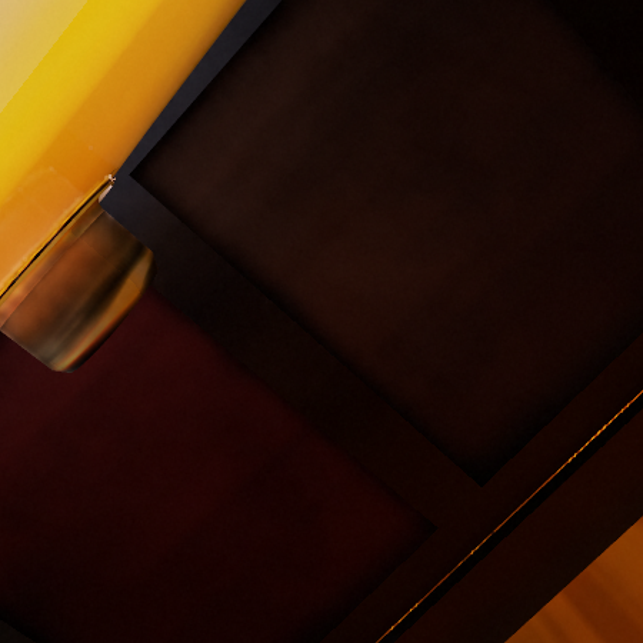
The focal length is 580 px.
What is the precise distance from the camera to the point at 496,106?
60.2 cm

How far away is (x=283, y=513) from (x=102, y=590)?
0.226 metres

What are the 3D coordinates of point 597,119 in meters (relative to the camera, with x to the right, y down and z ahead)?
(0.271, -0.212, 0.634)

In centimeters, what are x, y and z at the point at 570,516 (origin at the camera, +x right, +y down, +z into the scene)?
(26.4, 21.2, 73.4)

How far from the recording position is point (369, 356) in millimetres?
651

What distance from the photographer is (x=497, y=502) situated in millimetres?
727

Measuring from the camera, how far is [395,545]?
0.734 meters

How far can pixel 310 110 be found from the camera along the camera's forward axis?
555 mm

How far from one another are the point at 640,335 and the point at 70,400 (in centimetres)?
61.8

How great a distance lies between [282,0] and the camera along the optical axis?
1.696 ft

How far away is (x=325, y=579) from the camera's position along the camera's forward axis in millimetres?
725

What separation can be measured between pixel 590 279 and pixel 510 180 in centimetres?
14.8

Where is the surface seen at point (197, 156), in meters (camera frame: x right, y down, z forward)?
(-0.126, -0.163, 0.540)

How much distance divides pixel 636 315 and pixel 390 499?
13.46 inches

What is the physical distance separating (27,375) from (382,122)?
1.455 ft

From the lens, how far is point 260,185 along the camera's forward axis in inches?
22.21

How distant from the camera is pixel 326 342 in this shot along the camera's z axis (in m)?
0.634

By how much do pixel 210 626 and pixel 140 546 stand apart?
0.453ft
